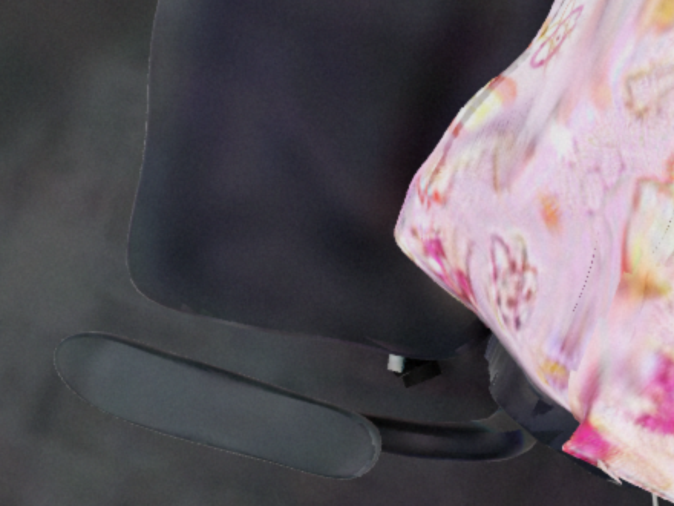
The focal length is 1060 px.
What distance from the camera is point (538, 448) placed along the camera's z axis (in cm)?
161.8

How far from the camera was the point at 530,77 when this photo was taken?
0.833 metres

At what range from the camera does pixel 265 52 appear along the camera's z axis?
118.2cm

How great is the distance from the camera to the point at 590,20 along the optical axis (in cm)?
75.1

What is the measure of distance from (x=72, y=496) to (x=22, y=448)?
116 millimetres

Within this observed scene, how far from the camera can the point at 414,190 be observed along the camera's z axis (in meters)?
0.974

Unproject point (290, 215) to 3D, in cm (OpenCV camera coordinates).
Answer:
(-5.0, -4.2, 116.7)

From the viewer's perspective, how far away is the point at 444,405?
1.655 metres

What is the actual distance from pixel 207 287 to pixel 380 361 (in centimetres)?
56.0

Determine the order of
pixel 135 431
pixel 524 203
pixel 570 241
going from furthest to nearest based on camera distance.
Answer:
1. pixel 135 431
2. pixel 524 203
3. pixel 570 241

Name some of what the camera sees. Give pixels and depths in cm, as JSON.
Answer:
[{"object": "pink patterned towel", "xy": [673, 105], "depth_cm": 58.5}]

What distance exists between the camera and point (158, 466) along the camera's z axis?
1.775 m

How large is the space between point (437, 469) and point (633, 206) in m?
1.093

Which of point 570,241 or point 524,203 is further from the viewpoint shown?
point 524,203

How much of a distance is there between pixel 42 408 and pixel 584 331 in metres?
1.338

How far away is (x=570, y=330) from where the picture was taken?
0.687 m

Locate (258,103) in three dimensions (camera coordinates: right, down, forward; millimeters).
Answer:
(-87, -167, 1184)

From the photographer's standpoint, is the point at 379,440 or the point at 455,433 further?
the point at 455,433
